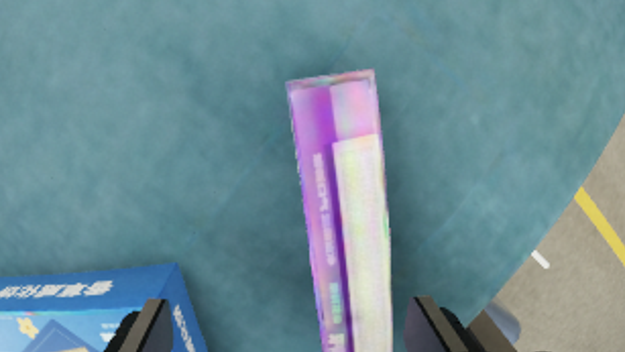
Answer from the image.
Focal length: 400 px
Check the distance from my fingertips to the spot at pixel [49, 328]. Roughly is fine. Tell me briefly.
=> About 6 in from the spot at pixel [49, 328].
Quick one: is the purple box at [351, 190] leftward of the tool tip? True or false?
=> false
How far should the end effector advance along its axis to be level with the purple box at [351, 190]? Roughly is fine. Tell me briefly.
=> Still 2 in.
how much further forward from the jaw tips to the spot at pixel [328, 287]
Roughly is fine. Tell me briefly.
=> The spot at pixel [328, 287]: 2 in.
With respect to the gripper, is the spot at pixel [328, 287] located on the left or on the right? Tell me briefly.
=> The spot at pixel [328, 287]? right.
